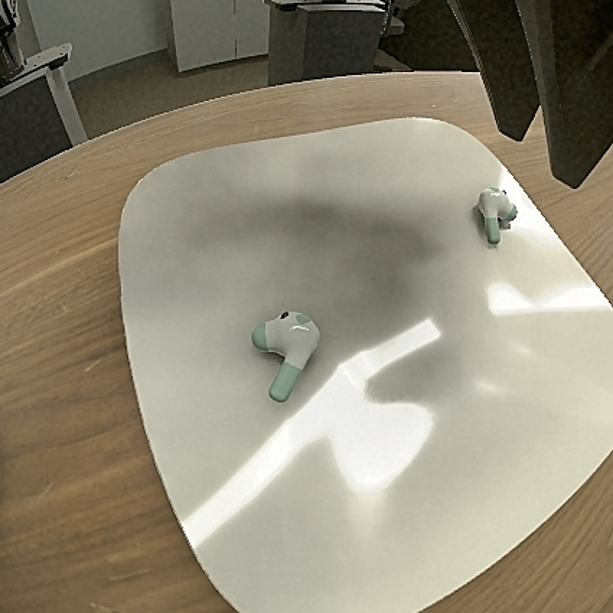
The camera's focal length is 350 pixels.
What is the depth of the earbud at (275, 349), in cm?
12.2
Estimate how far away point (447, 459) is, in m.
0.111
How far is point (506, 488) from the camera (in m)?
0.103
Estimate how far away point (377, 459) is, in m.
0.109
